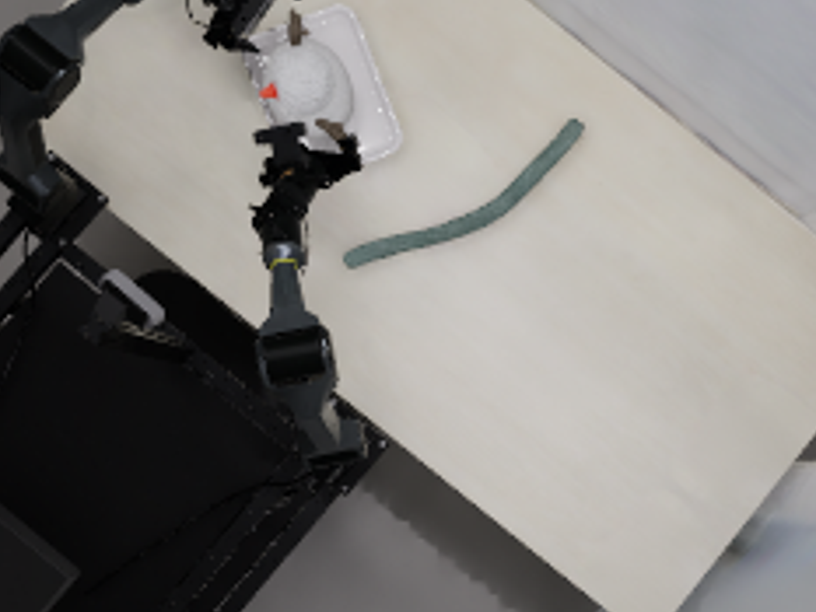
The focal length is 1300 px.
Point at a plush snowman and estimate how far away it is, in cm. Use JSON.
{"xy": [302, 92], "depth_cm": 196.1}
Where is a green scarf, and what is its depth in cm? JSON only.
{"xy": [565, 141], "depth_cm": 214.6}
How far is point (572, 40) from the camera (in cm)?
217.4
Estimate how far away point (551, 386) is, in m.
2.151
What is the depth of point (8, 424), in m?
2.105
